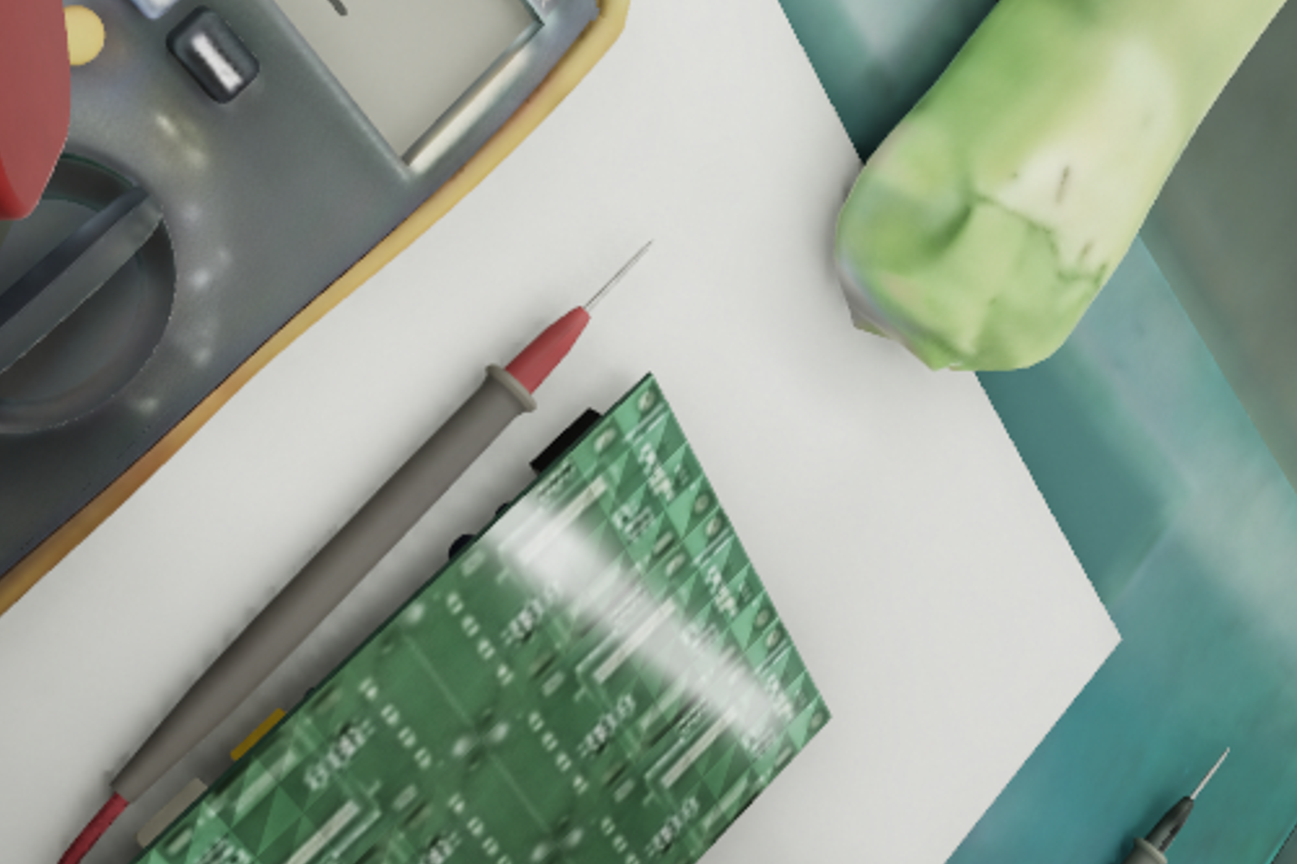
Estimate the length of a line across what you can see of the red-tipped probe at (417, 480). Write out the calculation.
Actual size ≈ 14.5 cm
Edges: (111, 787), (648, 250)
Apparent size = √((648 - 111)² + (787 - 250)²) = 759 px
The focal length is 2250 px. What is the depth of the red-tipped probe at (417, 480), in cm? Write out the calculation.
Depth = focal length · actual size / apparent size = 2250 · 14.5 / 759 = 43.0 cm
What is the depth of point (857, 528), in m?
0.555
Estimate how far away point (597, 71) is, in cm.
44.4
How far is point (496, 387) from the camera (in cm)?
44.4
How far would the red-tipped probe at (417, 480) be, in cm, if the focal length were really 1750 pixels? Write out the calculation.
Depth = focal length · actual size / apparent size = 1750 · 14.5 / 759 = 33.4 cm
